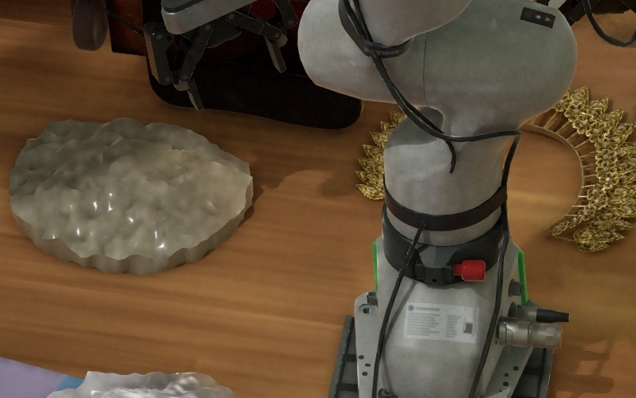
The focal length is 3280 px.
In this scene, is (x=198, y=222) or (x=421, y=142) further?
(x=198, y=222)

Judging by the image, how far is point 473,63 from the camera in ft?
9.631

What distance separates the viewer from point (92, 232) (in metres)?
3.340

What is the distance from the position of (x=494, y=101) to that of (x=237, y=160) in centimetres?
54.1

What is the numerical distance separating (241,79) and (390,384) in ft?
1.611

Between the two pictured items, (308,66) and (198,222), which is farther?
(198,222)

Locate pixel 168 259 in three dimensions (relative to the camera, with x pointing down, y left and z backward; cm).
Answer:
(6.1, 15.1, -332.4)

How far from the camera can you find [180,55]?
3.287 metres

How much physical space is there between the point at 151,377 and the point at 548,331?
379 millimetres

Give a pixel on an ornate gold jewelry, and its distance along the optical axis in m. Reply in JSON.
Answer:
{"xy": [594, 236], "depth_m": 3.319}

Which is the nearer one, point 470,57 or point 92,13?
point 470,57

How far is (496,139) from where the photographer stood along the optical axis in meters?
2.997

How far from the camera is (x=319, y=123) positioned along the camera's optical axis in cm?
347.8

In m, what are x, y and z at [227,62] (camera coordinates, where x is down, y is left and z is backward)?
(-0.145, 0.096, -3.484)

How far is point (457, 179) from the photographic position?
9.939 ft

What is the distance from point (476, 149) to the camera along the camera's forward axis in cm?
300.0

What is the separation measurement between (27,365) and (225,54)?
48.5 cm

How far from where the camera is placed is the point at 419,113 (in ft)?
9.685
